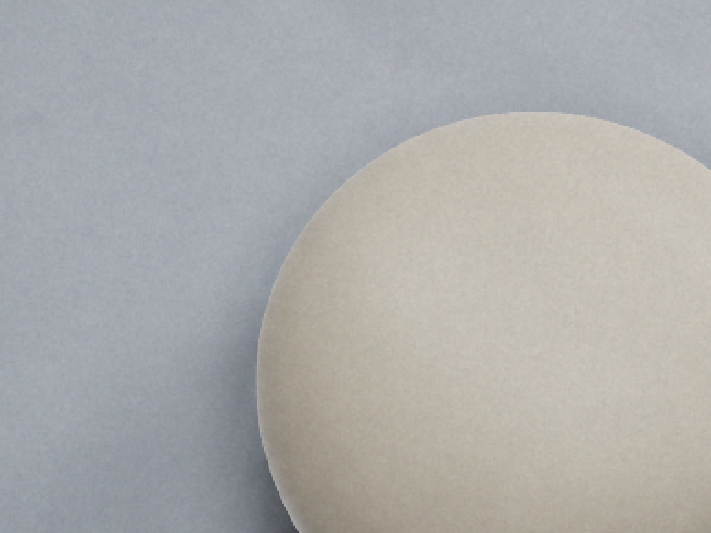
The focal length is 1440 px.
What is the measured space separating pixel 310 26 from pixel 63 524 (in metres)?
0.08

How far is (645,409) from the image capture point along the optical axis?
0.16m

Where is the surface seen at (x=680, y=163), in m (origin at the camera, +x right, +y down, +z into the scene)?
(0.040, -0.013, 0.174)

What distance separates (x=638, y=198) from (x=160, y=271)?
0.07 m

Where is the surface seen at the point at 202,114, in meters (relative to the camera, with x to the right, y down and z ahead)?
(-0.023, -0.023, 0.220)

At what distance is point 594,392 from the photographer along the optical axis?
15.7 centimetres

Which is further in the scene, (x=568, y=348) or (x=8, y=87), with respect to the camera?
(x=8, y=87)

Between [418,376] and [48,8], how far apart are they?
0.10 meters

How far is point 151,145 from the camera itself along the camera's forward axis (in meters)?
0.22

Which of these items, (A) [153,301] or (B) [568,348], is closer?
(B) [568,348]

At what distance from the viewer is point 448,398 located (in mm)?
158

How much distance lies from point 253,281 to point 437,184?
0.05 metres

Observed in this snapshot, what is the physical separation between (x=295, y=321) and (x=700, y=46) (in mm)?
89

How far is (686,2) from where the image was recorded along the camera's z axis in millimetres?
223

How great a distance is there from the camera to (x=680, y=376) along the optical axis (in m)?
0.16

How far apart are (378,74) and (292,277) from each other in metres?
0.06

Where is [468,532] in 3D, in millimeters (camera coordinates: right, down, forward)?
(12, 29, 155)

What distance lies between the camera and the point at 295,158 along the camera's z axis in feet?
0.71

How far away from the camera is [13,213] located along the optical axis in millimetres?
215

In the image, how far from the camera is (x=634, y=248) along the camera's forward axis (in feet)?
0.54
